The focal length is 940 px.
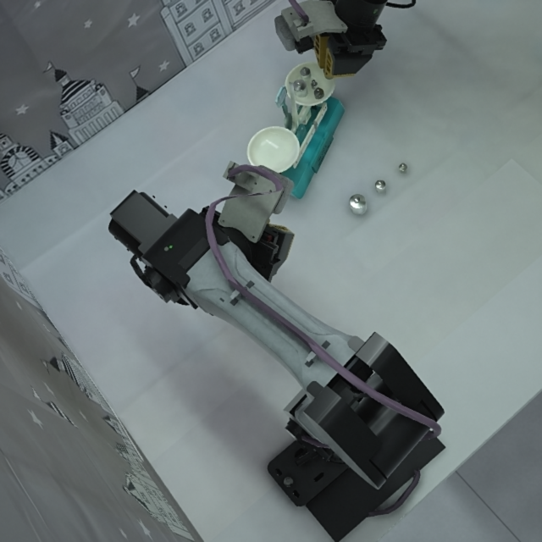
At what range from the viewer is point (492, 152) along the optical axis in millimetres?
1311

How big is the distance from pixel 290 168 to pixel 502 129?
30.2 centimetres

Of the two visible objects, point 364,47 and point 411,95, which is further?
point 411,95

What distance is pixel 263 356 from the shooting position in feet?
4.13

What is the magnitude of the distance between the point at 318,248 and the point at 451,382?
0.849 feet

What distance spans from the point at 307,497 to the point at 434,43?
0.68 metres

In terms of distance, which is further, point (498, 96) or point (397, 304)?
point (498, 96)

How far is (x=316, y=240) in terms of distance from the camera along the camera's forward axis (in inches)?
51.41

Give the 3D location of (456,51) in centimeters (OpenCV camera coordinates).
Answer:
(27.2, -32.1, 137.9)

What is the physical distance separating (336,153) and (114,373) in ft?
1.44

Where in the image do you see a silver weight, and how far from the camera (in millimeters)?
(354,203), 1291 millimeters

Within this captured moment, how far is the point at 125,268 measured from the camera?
52.69 inches

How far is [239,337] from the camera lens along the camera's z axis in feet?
4.18

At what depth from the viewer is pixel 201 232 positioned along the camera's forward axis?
0.89 metres

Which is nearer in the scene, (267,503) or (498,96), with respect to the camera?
(267,503)

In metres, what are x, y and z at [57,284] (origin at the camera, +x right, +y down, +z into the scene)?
(-0.305, 0.020, 1.346)

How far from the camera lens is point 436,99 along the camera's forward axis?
1.35m

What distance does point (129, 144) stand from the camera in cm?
141.2
